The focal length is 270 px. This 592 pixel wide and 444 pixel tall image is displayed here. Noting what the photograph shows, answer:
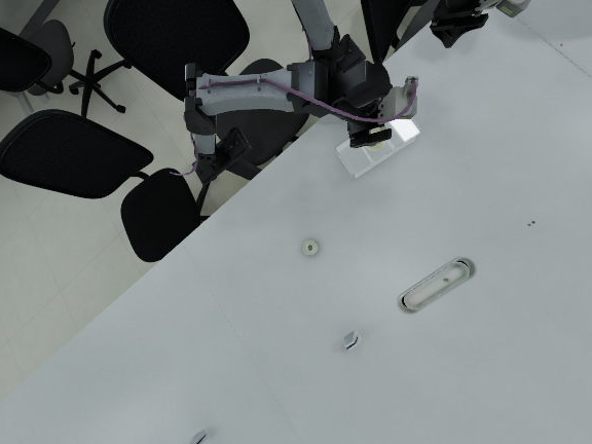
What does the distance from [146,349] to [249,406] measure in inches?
17.87

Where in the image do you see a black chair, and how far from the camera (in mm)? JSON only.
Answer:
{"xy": [163, 219], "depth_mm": 1398}

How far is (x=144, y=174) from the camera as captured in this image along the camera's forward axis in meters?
1.492

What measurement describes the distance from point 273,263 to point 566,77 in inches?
36.74

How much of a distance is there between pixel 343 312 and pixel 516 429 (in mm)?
491

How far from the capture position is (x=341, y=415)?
79.3 centimetres

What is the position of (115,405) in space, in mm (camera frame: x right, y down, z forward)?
(-712, 721, 1033)

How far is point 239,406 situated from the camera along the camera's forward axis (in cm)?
88.6

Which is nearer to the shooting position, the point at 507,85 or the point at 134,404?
the point at 507,85

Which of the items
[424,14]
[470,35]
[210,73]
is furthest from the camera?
[210,73]

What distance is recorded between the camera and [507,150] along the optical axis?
713mm

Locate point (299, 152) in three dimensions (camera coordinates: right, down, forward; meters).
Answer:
(0.010, -0.230, 0.877)

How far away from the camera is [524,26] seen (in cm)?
71.8

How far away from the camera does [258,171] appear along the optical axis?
3.956 ft

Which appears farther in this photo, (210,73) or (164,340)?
(210,73)

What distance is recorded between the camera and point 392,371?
29.97 inches

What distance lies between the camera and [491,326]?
0.701 meters

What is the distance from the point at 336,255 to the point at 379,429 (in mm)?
504

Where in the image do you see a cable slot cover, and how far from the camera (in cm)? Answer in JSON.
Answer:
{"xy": [446, 283], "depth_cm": 75.0}
